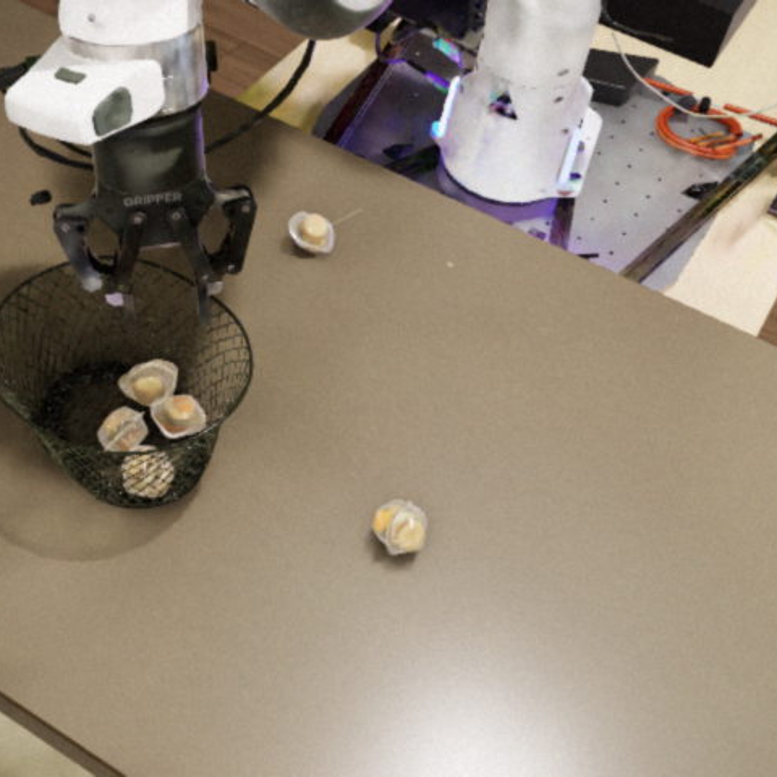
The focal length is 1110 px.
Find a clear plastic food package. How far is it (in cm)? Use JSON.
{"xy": [120, 421], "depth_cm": 86.5}
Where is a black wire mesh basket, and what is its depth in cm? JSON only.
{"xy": [59, 462], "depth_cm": 84.5}
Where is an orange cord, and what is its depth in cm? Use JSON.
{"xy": [661, 125], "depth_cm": 139.3}
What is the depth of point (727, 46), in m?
1.568
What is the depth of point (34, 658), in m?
0.776
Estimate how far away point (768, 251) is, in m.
1.299
